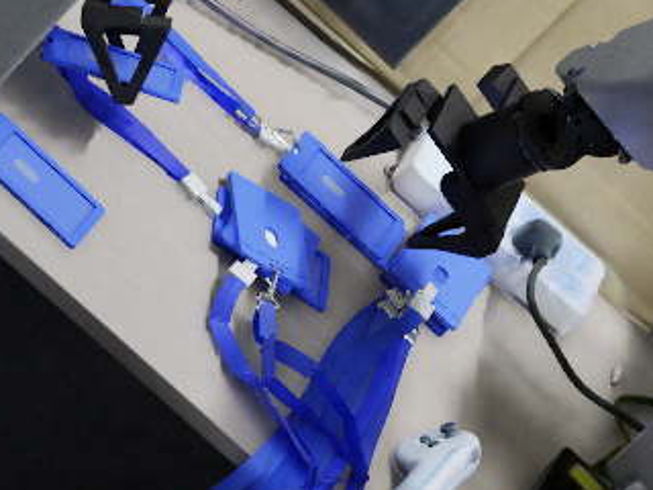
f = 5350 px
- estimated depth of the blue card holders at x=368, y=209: 4.26 m.
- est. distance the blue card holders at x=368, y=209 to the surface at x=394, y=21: 0.16 m.
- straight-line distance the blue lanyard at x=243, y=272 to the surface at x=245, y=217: 0.07 m.
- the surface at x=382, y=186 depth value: 4.31 m.
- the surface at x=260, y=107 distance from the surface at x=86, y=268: 0.35 m.
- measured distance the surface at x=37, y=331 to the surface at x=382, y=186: 0.43 m.
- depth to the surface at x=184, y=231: 4.08 m.
